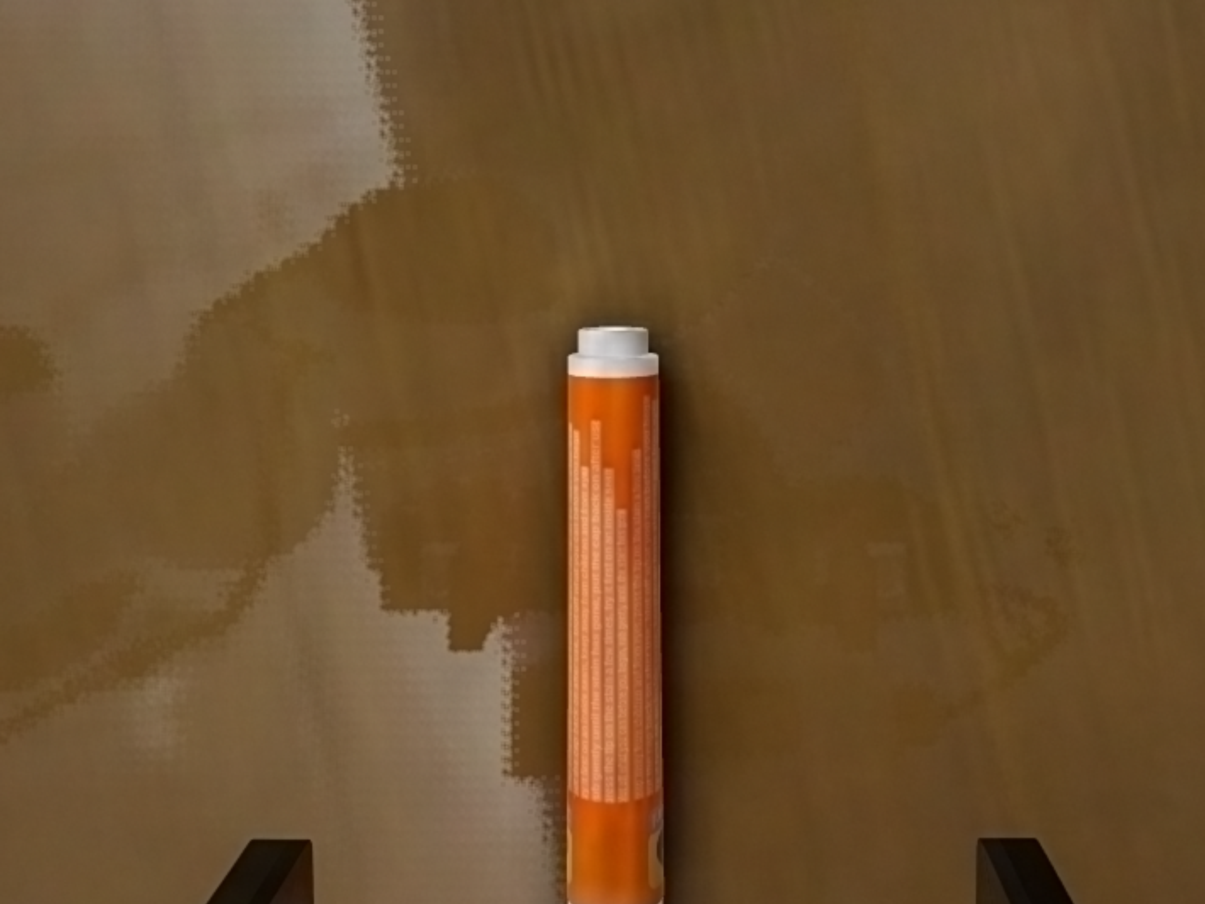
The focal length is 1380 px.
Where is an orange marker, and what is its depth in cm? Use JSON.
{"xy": [605, 480], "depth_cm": 23.2}
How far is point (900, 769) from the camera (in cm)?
25.1
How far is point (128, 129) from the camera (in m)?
0.245
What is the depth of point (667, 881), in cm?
25.2
